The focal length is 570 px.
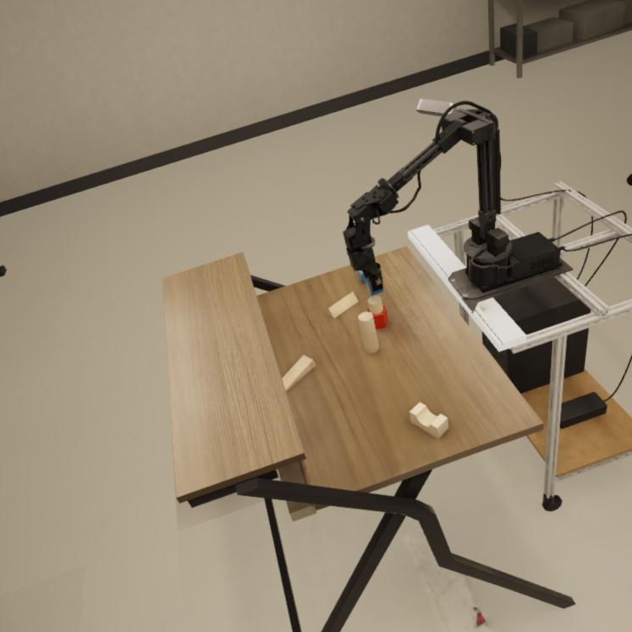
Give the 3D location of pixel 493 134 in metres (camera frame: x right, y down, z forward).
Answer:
(0.323, -0.330, 1.034)

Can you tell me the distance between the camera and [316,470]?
99.0 cm

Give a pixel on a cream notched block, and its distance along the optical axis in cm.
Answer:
[439,423], 97.6 cm

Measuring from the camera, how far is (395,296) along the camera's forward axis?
4.305 feet

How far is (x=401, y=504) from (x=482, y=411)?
0.22 meters

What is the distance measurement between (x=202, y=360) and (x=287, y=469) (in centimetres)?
26.1

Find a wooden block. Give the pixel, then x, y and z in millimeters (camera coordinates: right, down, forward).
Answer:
(290, 378), at (-52, 127, 1166)

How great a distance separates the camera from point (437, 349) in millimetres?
1153

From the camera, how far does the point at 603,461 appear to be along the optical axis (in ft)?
4.93

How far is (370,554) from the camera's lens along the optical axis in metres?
1.07

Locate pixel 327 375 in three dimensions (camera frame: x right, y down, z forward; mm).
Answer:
(24, 122, 1163)

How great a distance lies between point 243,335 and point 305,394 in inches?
6.74

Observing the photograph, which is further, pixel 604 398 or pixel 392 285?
pixel 604 398

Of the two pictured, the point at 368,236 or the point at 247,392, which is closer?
the point at 247,392

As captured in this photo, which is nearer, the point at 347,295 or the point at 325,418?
the point at 325,418

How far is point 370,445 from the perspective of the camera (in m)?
1.01

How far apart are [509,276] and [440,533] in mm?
570

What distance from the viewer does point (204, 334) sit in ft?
3.72

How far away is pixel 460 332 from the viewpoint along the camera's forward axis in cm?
117.7

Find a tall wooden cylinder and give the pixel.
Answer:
(369, 330)
